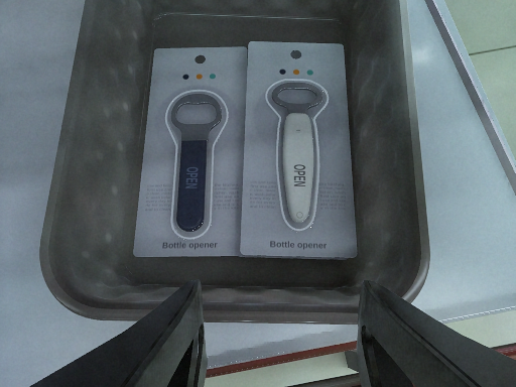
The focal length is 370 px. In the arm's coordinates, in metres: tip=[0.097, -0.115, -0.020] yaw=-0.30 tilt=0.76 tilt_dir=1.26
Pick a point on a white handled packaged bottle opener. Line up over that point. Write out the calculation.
White handled packaged bottle opener: at (280, 195)
Where the gripper would land: (268, 310)
Error right in the image ≈ 0.010 m
Error up in the image ≈ 0.072 m
Image right, in the arm's axes = (cos(yaw), sin(yaw)) = (cos(-0.30), sin(-0.30)) = (0.955, -0.296)
Image up, in the arm's axes = (-sin(yaw), cos(yaw)) = (0.296, 0.955)
Move = error right × image right + error up × image up = 0.010 × (0.955, -0.296) + 0.072 × (0.296, 0.955) = (0.031, 0.066) m
Goal = tip + move = (0.097, -0.115) + (0.031, 0.066) = (0.128, -0.049) m
Distance to move = √(0.031² + 0.066²) = 0.073 m
Lined up before moving (within 0.02 m)? 0.073 ≥ 0.02, so no
